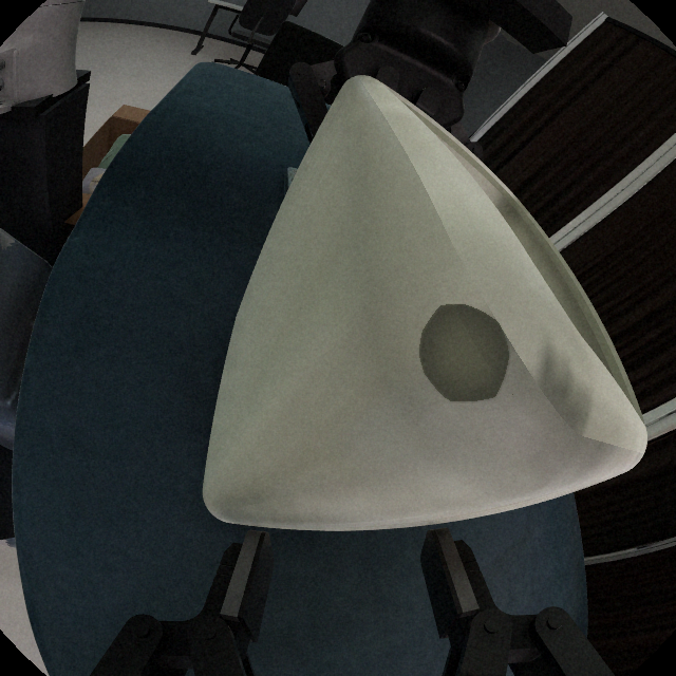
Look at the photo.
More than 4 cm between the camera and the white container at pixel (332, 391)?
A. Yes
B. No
B

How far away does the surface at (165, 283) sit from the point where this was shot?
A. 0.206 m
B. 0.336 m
A

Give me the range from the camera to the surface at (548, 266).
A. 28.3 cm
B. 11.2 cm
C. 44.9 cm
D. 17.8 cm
B

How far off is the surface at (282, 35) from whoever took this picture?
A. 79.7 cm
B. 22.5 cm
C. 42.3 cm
A

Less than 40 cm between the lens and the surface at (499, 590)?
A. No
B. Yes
B

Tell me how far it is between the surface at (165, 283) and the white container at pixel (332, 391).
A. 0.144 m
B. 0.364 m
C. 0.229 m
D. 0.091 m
C

